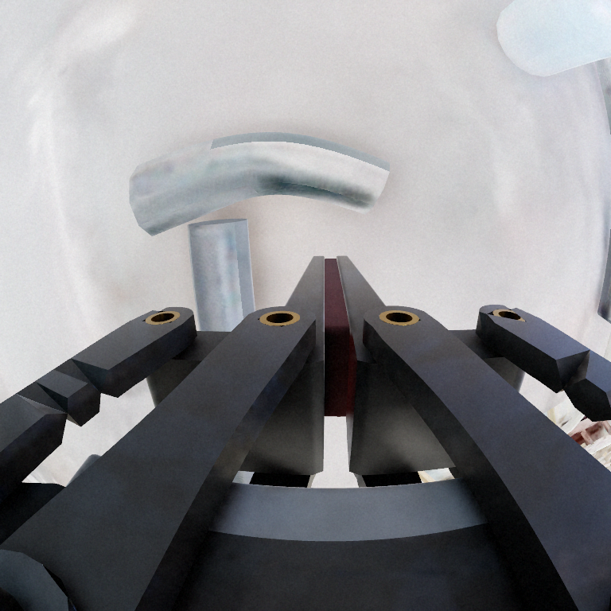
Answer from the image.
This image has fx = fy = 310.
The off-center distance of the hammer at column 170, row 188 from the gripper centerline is 7.3cm left.
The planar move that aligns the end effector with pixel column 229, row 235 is 5.0cm left and 1.7cm up.
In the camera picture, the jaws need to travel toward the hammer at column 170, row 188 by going up.
